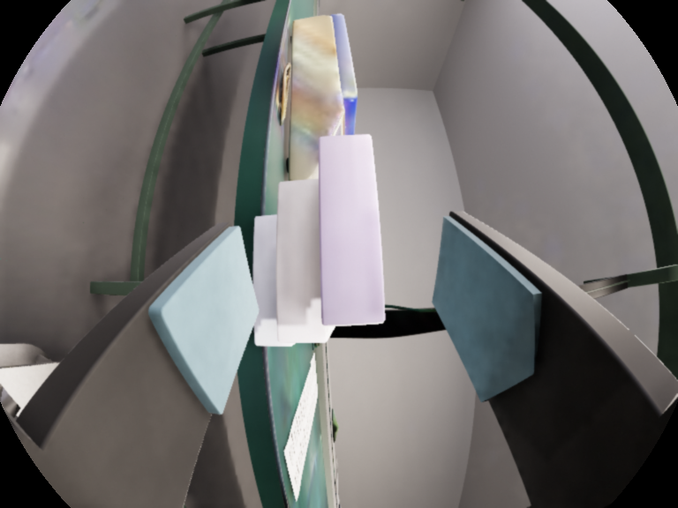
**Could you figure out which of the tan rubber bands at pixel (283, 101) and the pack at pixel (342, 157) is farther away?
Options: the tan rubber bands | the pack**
the tan rubber bands

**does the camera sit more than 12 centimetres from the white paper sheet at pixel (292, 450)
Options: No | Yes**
Yes

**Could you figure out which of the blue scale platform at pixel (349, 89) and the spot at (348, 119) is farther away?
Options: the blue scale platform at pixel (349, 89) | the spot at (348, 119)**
the spot at (348, 119)

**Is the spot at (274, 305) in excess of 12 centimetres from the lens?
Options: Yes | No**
Yes

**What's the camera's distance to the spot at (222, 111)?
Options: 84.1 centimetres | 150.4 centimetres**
150.4 centimetres

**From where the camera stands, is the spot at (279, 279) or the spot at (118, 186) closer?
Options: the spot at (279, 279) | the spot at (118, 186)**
the spot at (279, 279)

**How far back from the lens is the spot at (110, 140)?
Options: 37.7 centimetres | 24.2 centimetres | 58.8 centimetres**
58.8 centimetres

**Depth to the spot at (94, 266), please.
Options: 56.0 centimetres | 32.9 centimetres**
56.0 centimetres

